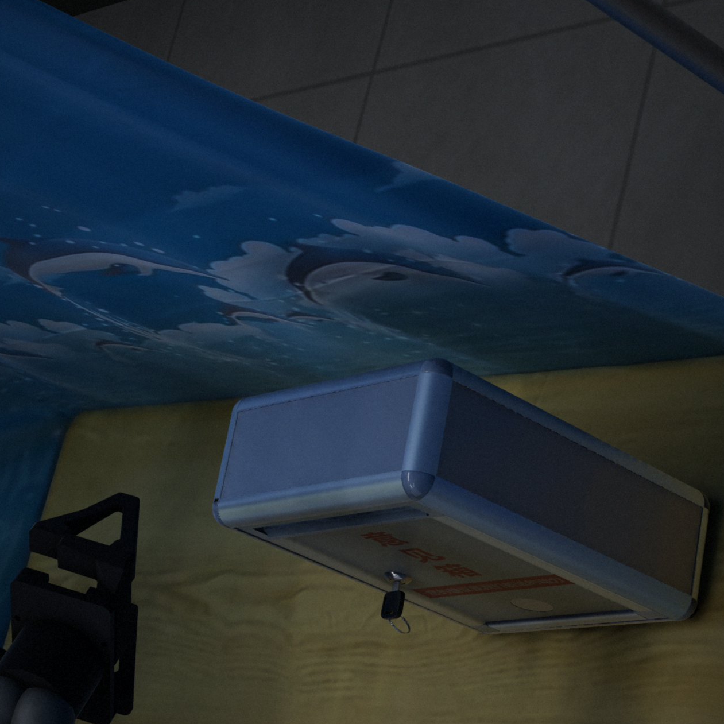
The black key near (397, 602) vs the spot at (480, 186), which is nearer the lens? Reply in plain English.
The black key near (397, 602), by the look of it.
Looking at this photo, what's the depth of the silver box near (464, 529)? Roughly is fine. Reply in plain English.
It's about 1.5m away.
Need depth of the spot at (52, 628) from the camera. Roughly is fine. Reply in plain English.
1.3m or so.
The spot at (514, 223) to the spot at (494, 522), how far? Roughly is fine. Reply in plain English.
Looks like 0.2m.
